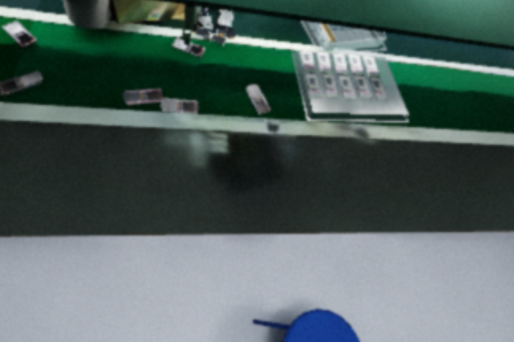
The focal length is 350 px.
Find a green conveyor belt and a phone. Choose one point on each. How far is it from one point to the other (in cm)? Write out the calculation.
Green conveyor belt: at (73, 53), depth ≈ 135.7 cm
Phone: at (8, 85), depth ≈ 121.6 cm
Gap in the image plane ≈ 21.1 cm
Depth gap = 135.7 - 121.6 = 14.1 cm
Distance = sqrt(gap in the image plane^2 + depth gap^2) = sqrt(21.1^2 + 14.1^2) = 25.4 cm
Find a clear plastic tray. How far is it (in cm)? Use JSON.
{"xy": [312, 113], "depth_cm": 143.7}
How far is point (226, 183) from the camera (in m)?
1.219
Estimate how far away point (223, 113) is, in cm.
137.2
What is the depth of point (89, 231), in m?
1.039
